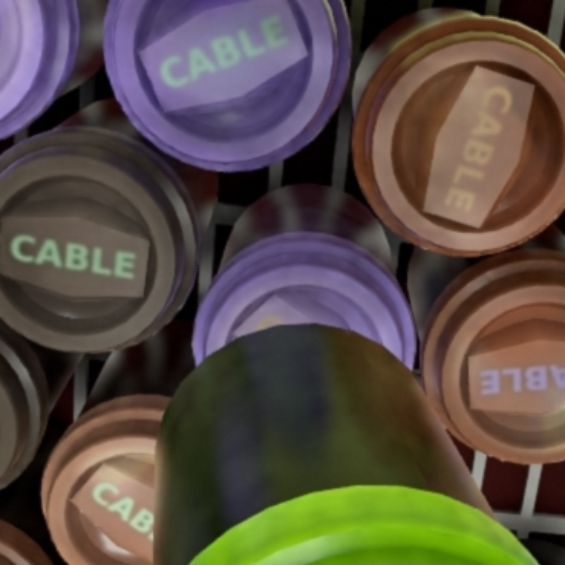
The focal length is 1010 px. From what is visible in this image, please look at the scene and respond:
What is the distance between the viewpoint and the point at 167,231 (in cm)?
21.5

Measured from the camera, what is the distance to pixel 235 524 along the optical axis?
0.373ft

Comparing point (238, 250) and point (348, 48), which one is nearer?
point (348, 48)

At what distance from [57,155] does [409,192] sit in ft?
0.24

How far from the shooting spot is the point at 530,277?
0.22m

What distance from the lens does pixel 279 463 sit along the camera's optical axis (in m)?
0.12

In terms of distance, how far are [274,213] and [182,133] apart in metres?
0.05

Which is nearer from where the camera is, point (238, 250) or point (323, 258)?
point (323, 258)

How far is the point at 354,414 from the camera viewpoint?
0.430 ft

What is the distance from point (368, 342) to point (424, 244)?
6.4cm

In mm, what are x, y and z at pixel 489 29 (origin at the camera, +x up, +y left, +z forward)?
(52, -42, 206)

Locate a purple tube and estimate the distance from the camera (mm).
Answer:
[207, 94], 206 mm

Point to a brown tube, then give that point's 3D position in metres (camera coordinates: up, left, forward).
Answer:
(447, 104), at (0.036, -0.034, 0.206)

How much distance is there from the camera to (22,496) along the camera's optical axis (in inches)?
10.74

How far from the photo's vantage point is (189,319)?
30.3 cm

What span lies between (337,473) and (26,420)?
138 mm

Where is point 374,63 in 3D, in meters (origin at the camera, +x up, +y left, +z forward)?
(0.051, -0.022, 0.237)

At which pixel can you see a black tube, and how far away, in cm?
(84, 279), 21.9 cm

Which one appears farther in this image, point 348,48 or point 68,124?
point 68,124

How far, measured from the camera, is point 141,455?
0.778ft
